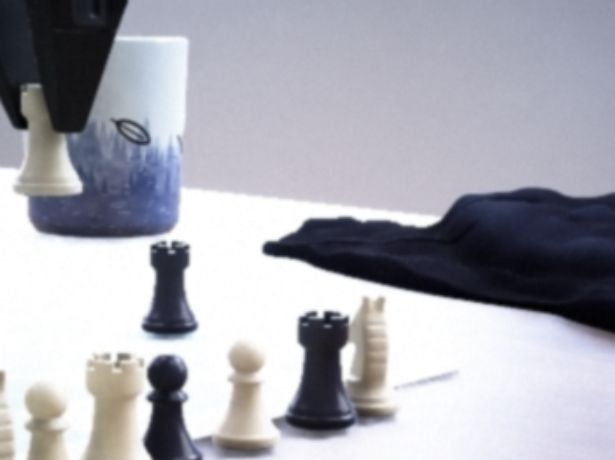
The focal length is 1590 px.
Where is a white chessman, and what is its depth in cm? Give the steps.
Position in the image: (34, 179)
Opposite edges: (47, 107), (47, 195)
Apparent span = 195 - 107 = 88 px
True span: about 2.8 cm
Distance from the camera = focal length * true span / apparent span = 1590 * 2.8 / 88 = 50.6 cm
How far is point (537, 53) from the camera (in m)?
2.376
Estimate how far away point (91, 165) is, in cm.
90.8
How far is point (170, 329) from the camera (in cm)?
62.7
